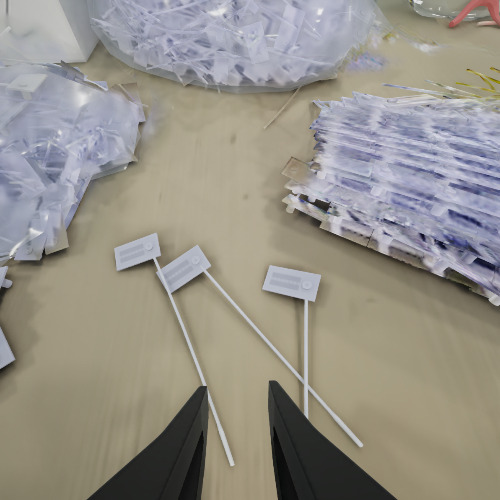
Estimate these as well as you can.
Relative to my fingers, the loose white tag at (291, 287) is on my right.
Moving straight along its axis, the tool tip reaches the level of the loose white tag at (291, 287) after 0.094 m.
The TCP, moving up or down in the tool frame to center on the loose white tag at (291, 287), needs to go 0.007 m up.
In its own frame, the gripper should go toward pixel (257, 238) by 0.016 m to the right and 0.034 m up.
